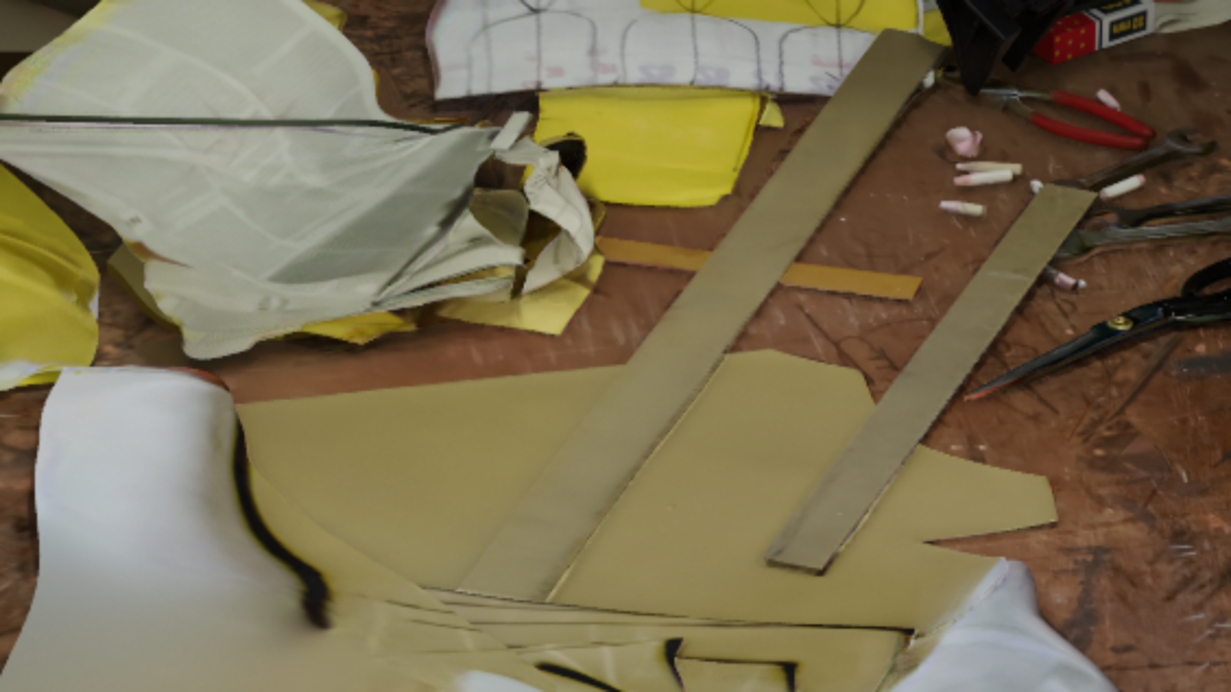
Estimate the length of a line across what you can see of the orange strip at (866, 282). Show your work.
Actual size ≈ 9.0 cm
Opposite edges: (785, 273), (920, 289)
Size in the image = √((920 - 785)² + (289 - 273)²) = 136 px
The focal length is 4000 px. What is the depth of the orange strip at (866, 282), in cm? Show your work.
Depth = focal length × actual size / size in the image = 4000 × 9.0 / 136 = 264.7 cm
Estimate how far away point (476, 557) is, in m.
2.35
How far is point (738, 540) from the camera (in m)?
2.35
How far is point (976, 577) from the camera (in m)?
2.27
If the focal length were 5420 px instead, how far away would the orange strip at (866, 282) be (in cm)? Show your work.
Depth = focal length × actual size / size in the image = 5420 × 9.0 / 136 = 358.7 cm
